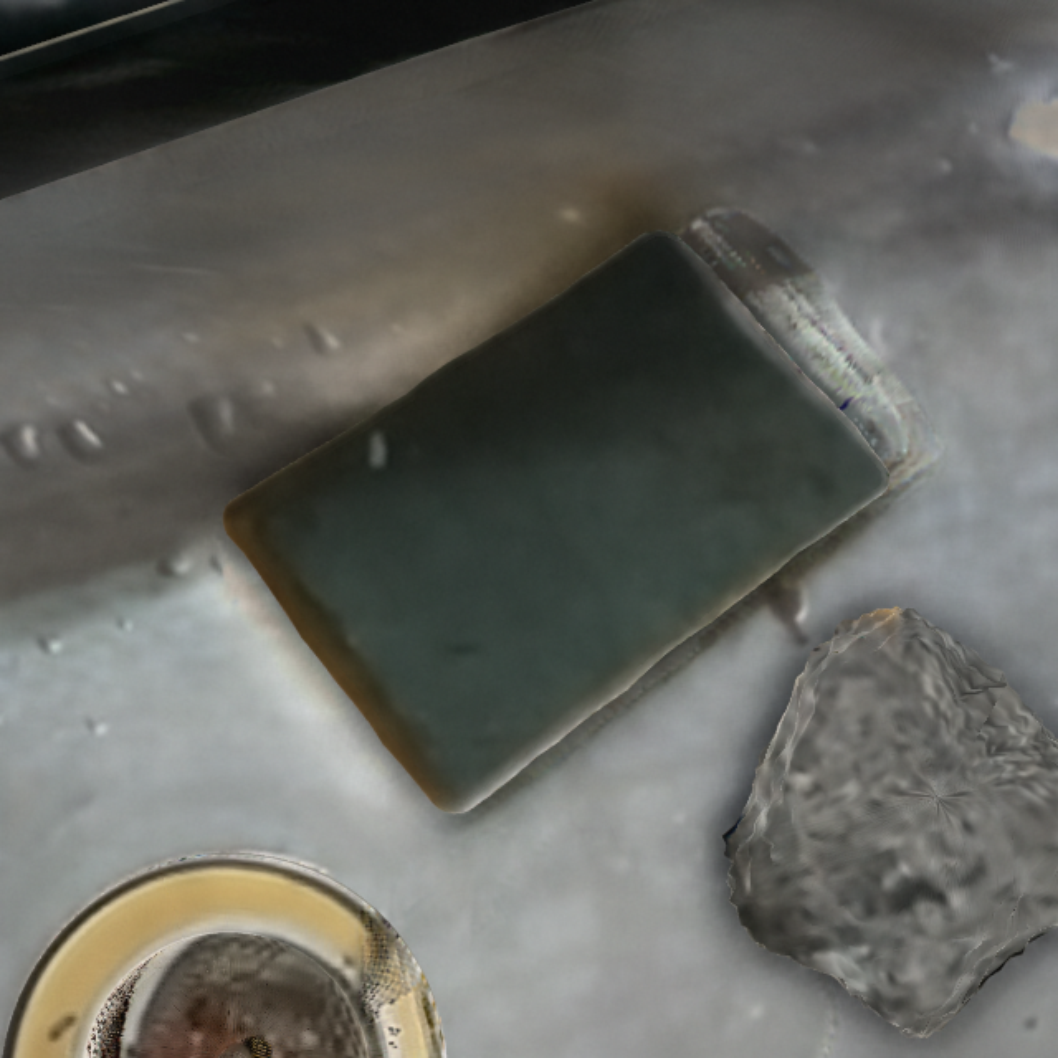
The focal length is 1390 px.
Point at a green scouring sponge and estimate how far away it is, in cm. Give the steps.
Position in the image: (509, 604)
Opposite edges: (329, 672), (770, 334)
Size in the image = sqrt((770 - 329)^2 + (672 - 334)^2) = 556 px
True size ≈ 11.4 cm
Distance = focal length * true size / size in the image = 1390 * 11.4 / 556 = 28.5 cm
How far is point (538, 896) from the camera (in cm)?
30.3
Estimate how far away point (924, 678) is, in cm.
28.3
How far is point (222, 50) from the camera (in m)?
0.167
